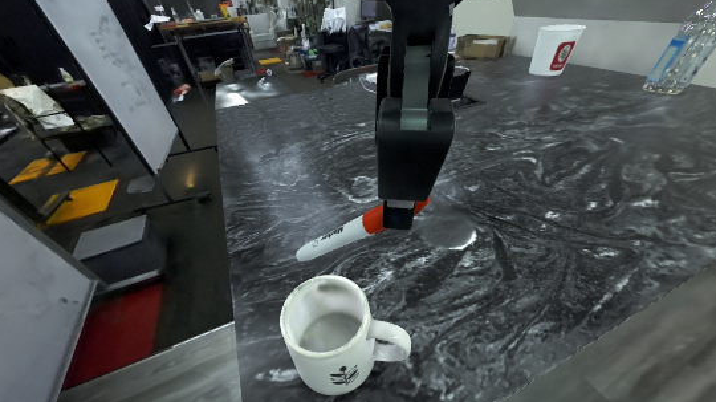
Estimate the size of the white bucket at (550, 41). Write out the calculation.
Actual span ≈ 21.4 cm
Edges: (550, 75), (563, 25)
Span in the image = √((563 − 550)² + (75 − 25)²) = 52 px
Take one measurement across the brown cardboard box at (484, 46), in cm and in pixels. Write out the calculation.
Actual span ≈ 27.7 cm
Edges: (456, 44), (507, 48)
Span in the image = √((507 − 456)² + (48 − 44)²) = 51 px
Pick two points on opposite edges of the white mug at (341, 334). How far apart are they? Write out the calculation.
Actual span ≈ 12.8 cm
Edges: (309, 279), (367, 377)
Span in the image = √((367 − 309)² + (377 − 279)²) = 114 px
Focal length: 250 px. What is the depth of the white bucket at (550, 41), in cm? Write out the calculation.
Depth = focal length × actual span ÷ span in the image = 250 × 21.4 ÷ 52 = 102.9 cm
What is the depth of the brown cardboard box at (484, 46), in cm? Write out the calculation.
Depth = focal length × actual span ÷ span in the image = 250 × 27.7 ÷ 51 = 135.8 cm
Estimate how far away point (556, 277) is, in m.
0.382
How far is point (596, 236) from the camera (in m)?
0.434
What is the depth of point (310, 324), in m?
0.336
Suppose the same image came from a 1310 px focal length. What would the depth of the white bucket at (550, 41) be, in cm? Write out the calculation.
Depth = focal length × actual span ÷ span in the image = 1310 × 21.4 ÷ 52 = 539.1 cm
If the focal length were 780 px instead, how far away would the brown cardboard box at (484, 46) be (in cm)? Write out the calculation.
Depth = focal length × actual span ÷ span in the image = 780 × 27.7 ÷ 51 = 423.6 cm
